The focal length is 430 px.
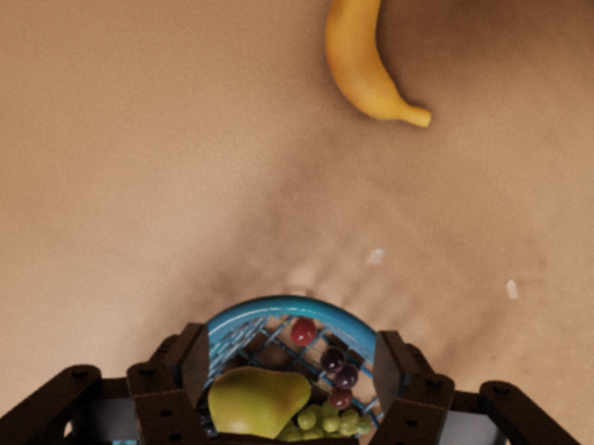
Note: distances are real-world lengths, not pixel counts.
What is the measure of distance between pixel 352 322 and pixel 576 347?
33.6 centimetres

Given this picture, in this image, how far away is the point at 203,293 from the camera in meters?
0.363

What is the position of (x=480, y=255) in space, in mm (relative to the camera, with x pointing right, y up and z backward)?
(163, -28, -357)

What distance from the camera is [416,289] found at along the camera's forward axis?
1.186 ft

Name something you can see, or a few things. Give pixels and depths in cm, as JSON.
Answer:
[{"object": "green fruit", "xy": [236, 392], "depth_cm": 31.2}, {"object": "basket", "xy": [248, 318], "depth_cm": 18.4}, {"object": "banana", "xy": [362, 75], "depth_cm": 30.4}]

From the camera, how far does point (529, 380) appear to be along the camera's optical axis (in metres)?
0.375

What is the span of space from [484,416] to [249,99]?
0.298 metres

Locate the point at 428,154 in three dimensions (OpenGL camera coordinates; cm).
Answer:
(11.0, 5.8, -34.5)

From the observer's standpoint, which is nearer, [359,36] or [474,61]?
[359,36]

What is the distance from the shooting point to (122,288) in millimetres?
363

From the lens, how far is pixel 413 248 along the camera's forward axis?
356 mm

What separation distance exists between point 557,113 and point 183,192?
1.122ft

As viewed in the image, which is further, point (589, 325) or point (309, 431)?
point (589, 325)

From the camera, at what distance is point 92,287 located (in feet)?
1.191

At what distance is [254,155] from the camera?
34.6cm

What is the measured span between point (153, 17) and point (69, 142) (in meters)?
0.132

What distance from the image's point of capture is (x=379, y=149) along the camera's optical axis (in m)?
0.345
